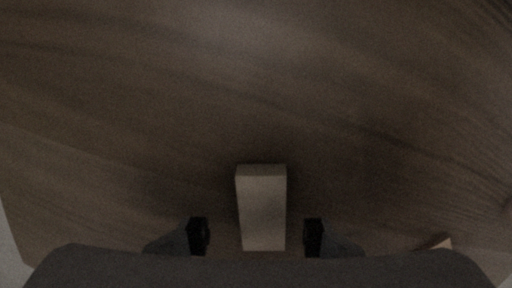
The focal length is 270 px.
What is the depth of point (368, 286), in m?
0.087
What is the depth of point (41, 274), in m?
0.080
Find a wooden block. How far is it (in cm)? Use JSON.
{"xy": [261, 199], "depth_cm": 15.4}
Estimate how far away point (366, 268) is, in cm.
9.6
